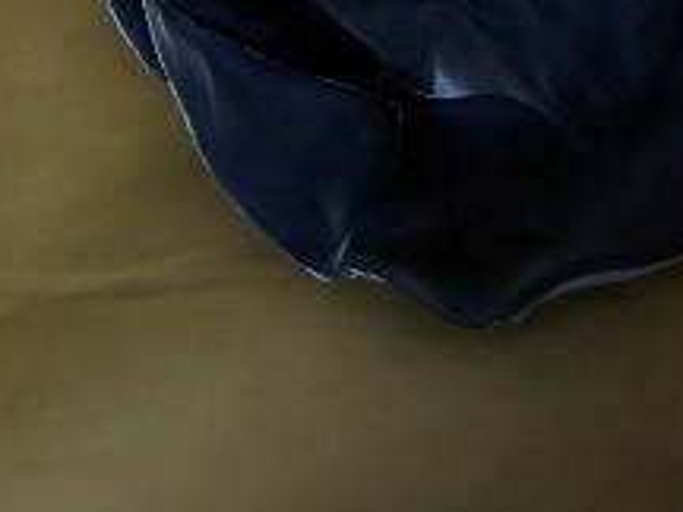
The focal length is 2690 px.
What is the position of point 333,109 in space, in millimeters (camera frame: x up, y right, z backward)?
(44, -2, -801)

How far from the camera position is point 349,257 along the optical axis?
80.2 centimetres

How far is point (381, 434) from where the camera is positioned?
2.631ft

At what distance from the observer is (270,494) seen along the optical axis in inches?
31.56

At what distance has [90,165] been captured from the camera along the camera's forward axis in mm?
887

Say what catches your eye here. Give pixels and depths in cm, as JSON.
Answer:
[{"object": "dark navy cloth", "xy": [586, 1], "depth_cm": 79.5}]

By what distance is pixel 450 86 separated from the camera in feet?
2.691

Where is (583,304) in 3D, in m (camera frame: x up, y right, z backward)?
(-0.015, 0.072, -0.810)

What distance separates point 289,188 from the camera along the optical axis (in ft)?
2.694

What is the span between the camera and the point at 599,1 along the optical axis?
795 mm

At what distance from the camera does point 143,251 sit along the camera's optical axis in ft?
2.808
